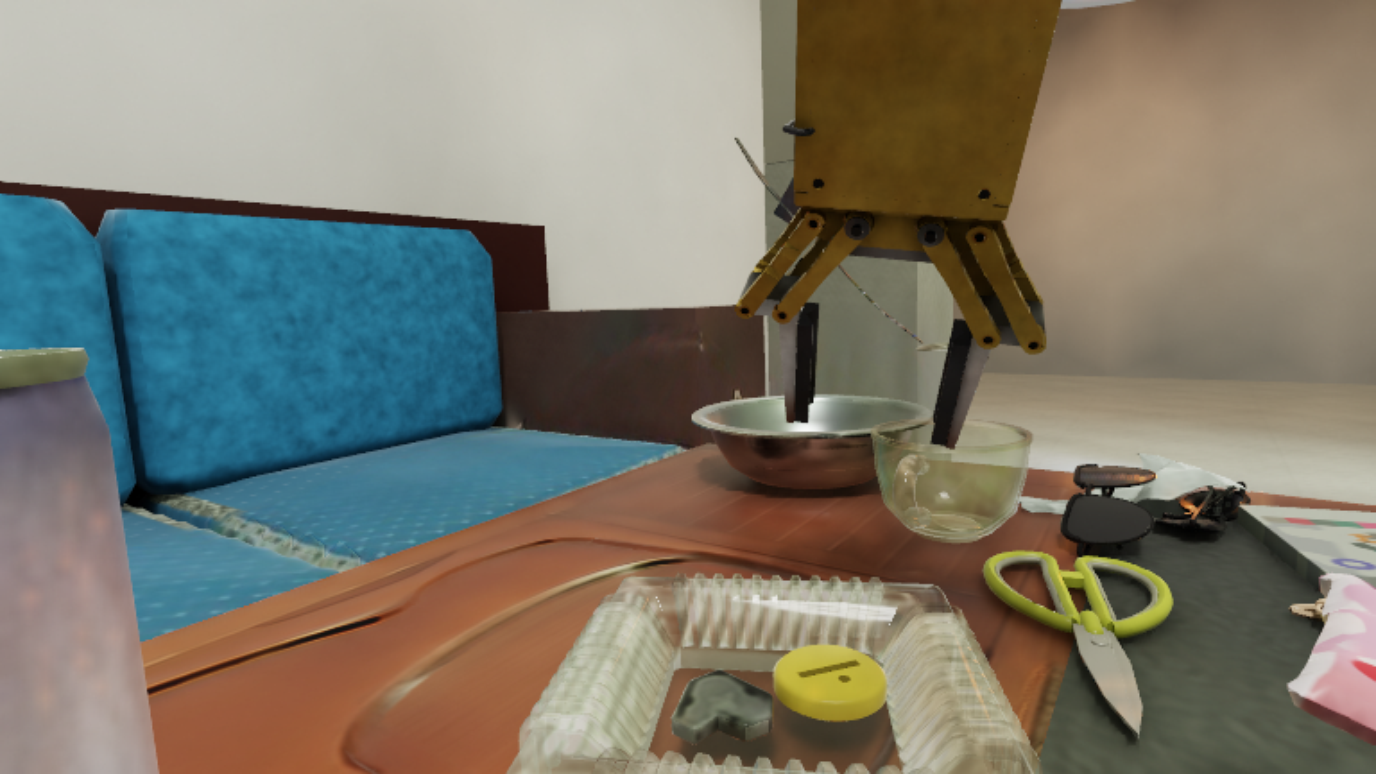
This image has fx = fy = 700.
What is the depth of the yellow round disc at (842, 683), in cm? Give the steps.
True size ≈ 4.6 cm
Endpoints: (774, 683), (886, 683)
Size in the image = 886 - 774 = 112 px
Depth = focal length × true size / size in the image = 700 × 4.6 / 112 = 28.7 cm
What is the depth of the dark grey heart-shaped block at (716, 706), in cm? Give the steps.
True size ≈ 3.8 cm
Endpoints: (677, 706), (773, 706)
Size in the image = 773 - 677 = 96 px
Depth = focal length × true size / size in the image = 700 × 3.8 / 96 = 27.7 cm
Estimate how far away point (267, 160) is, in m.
1.644
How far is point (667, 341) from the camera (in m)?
1.565
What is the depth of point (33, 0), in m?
1.304
